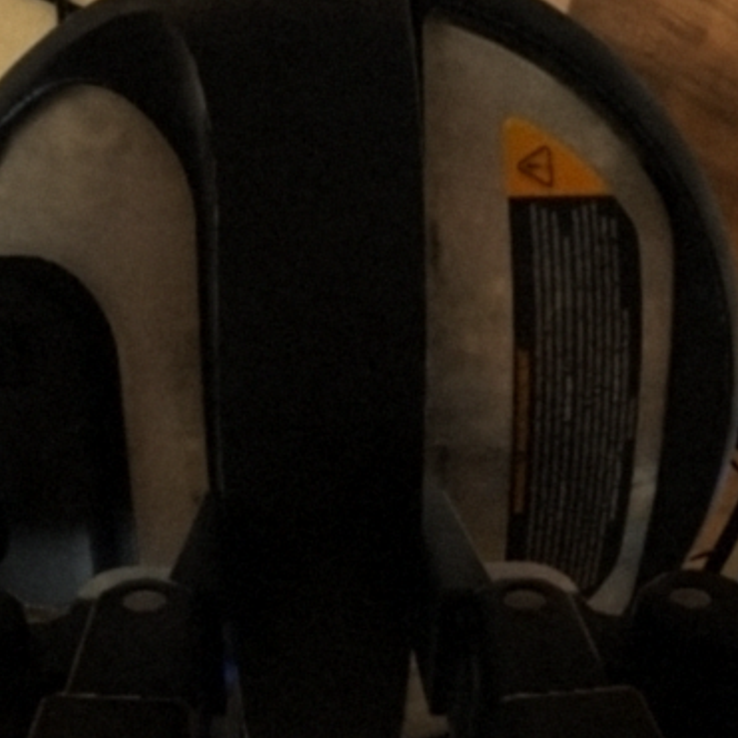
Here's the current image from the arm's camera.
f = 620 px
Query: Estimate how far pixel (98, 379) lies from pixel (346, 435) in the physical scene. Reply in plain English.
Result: The vector from pixel (346, 435) to pixel (98, 379) has a length of 2.8 inches.
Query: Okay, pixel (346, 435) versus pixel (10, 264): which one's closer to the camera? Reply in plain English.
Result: Comparing pixel (346, 435) with pixel (10, 264), the nearer to the camera is pixel (346, 435).
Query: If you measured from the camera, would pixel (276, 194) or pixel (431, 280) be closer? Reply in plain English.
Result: For pixel (276, 194) versus pixel (431, 280), closer to the camera is pixel (276, 194).
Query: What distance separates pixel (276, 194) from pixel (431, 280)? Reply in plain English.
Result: The Euclidean distance from pixel (276, 194) to pixel (431, 280) measures 2.1 inches.
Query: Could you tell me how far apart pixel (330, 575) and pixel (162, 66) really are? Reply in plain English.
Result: A straight line from pixel (330, 575) to pixel (162, 66) would be 4.1 inches long.
